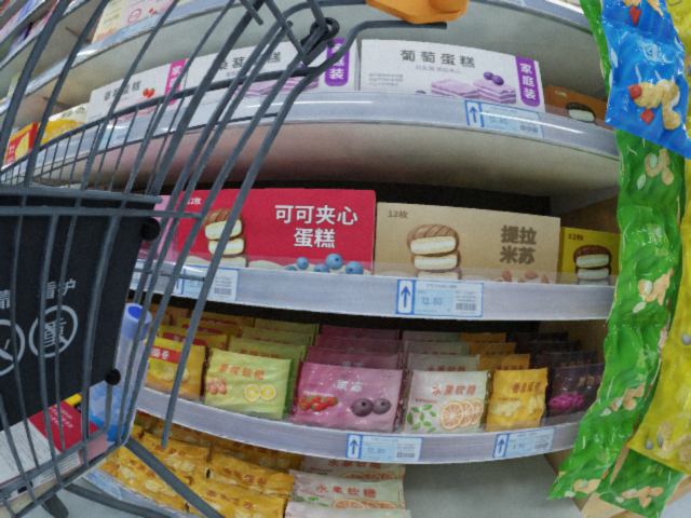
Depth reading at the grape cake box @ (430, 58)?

11.8 in

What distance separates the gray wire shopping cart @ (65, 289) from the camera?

4.4 in

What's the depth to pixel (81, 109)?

14.5 in

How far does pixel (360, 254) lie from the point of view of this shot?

13.0 in

